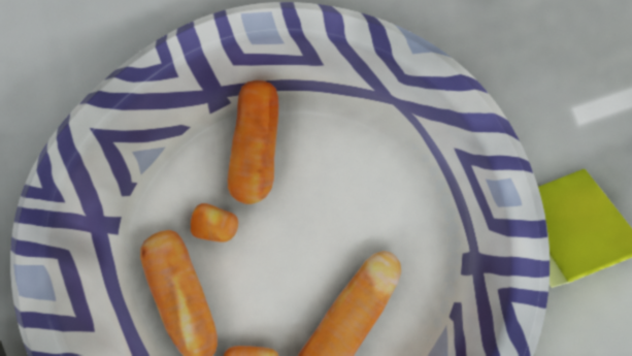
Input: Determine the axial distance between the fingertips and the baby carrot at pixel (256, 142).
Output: ~13.0 centimeters
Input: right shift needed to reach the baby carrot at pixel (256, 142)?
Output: no
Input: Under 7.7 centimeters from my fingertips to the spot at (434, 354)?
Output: no
